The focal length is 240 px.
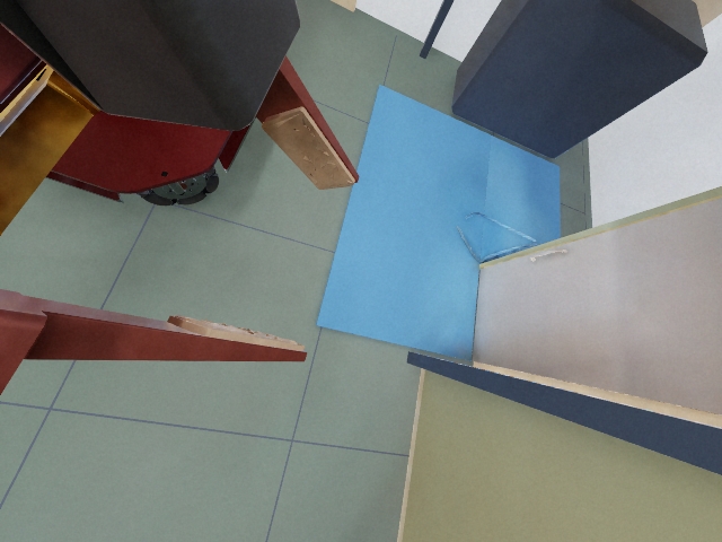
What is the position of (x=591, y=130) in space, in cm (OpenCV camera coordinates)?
(101.5, -61.8, 105.0)

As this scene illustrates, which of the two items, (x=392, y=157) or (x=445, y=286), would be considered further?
(x=392, y=157)

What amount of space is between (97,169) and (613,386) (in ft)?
3.812

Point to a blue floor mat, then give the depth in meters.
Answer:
[399, 273], 0.883 meters

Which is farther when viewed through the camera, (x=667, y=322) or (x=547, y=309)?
(x=547, y=309)

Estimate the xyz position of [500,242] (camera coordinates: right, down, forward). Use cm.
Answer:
(60.6, -12.5, 103.9)

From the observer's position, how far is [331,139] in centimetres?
9.6

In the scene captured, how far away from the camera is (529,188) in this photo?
3.796ft

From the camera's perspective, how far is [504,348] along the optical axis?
0.763m

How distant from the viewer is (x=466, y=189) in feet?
3.450

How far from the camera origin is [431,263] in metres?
0.927

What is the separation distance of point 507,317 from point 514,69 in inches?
36.45

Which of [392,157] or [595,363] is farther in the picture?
[392,157]

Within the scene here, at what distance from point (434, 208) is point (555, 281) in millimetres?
492

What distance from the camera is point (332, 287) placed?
0.808 metres

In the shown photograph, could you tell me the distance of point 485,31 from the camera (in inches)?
38.67

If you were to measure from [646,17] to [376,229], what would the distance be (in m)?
1.026

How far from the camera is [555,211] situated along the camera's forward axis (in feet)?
3.835
